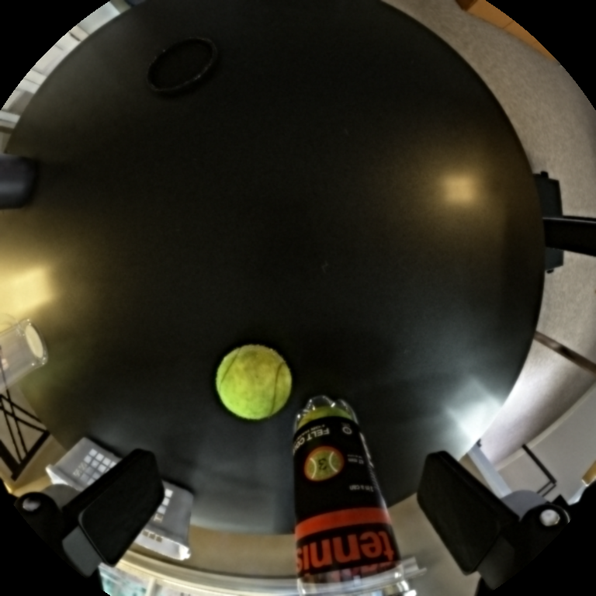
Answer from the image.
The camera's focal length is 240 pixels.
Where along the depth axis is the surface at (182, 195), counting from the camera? Roughly 196 millimetres.
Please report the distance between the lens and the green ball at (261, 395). Roughly 178 millimetres.
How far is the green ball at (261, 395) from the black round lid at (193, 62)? Roughly 337 millimetres.
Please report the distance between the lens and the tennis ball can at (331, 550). Roughly 86 millimetres.
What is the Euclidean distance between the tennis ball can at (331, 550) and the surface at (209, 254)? Roughly 249 millimetres.
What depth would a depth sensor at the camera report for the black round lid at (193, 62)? Roughly 152 millimetres.
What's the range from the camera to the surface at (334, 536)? Roughly 96 millimetres.
